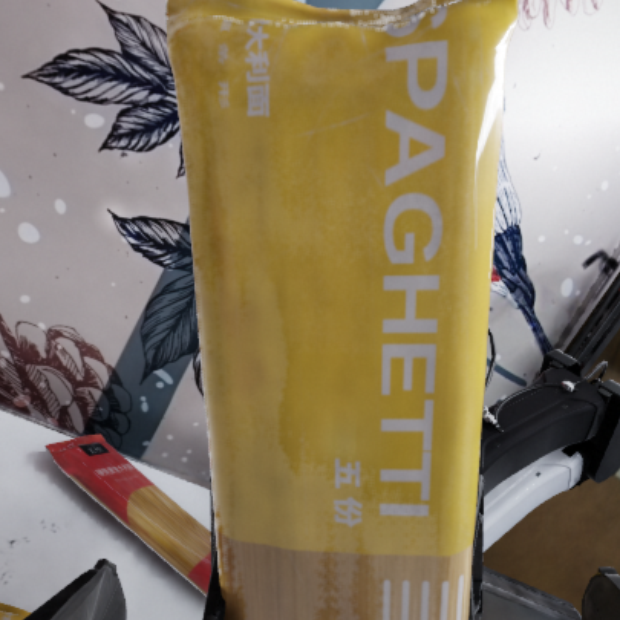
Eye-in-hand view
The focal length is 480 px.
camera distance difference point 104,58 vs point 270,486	0.46 m
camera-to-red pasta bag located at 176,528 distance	0.51 m
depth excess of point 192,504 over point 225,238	0.48 m
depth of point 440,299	0.12 m
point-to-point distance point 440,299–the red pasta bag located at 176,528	0.49 m
